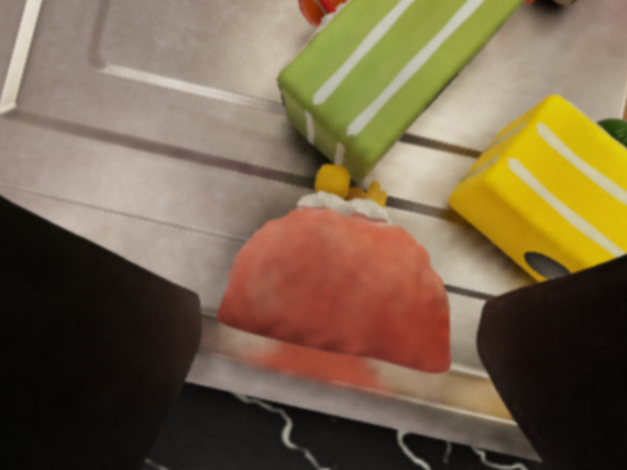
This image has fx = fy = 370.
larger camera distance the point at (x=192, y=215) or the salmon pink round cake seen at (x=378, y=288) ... the point at (x=192, y=215)
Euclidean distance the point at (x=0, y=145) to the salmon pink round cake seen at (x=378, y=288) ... 128 millimeters
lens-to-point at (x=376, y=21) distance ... 93 millimeters
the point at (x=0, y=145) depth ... 119 millimeters
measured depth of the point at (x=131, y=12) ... 123 millimeters
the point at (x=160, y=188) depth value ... 118 millimeters
